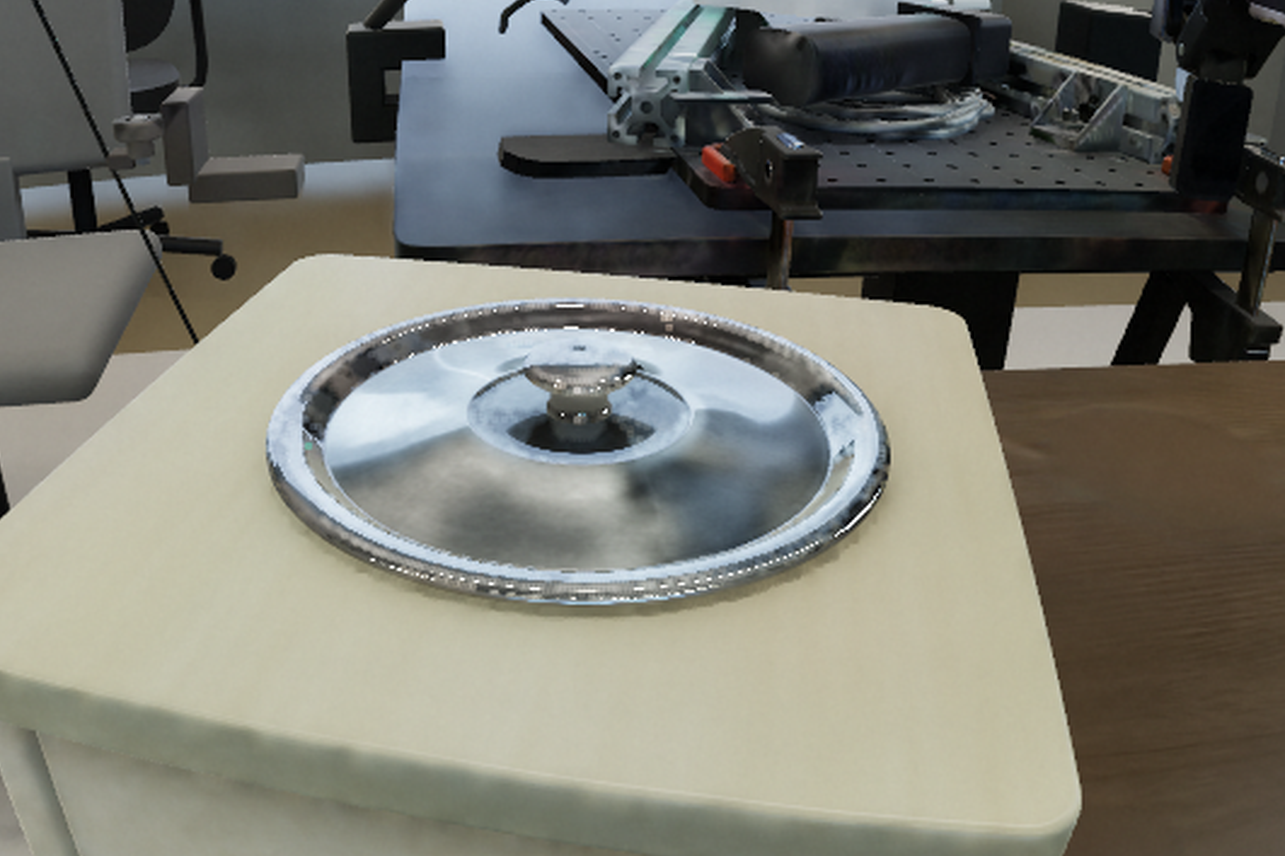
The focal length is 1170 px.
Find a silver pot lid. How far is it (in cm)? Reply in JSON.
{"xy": [439, 409], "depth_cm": 18.7}
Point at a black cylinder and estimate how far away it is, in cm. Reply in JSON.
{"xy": [889, 68], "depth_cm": 60.5}
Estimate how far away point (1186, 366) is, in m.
0.484
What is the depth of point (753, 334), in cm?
21.3
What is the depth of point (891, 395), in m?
0.200
